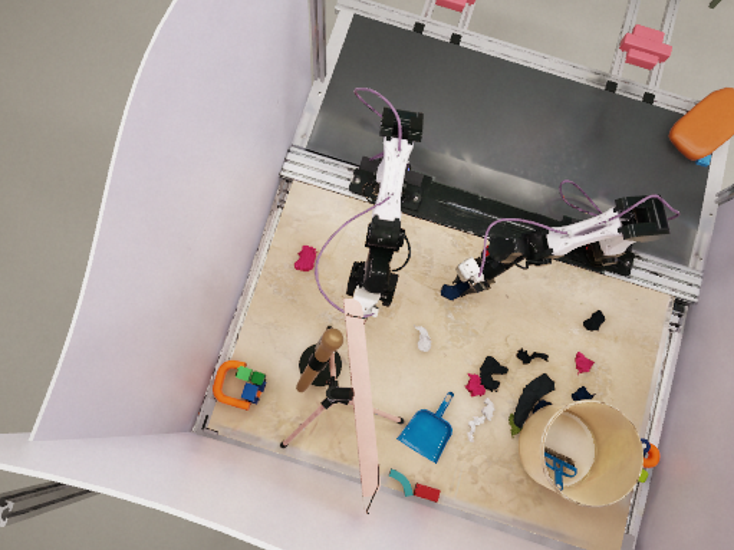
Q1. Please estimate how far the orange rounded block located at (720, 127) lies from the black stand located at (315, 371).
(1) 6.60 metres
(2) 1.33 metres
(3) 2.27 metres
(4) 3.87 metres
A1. 2

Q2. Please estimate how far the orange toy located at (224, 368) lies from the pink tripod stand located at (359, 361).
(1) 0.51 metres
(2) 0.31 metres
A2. 1

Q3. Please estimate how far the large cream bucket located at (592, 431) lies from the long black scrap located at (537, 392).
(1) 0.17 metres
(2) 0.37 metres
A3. 1

